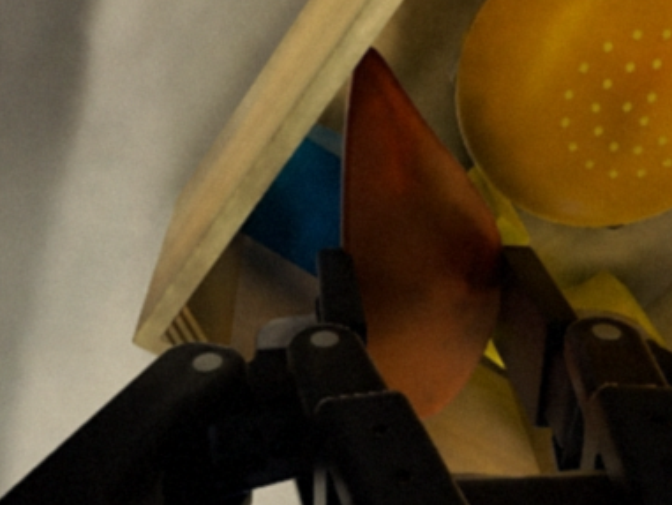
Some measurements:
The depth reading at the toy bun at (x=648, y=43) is six inches.
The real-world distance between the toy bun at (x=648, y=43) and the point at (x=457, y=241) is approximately two inches.
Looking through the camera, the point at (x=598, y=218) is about seven inches away.
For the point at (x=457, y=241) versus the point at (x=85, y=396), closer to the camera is the point at (x=457, y=241).
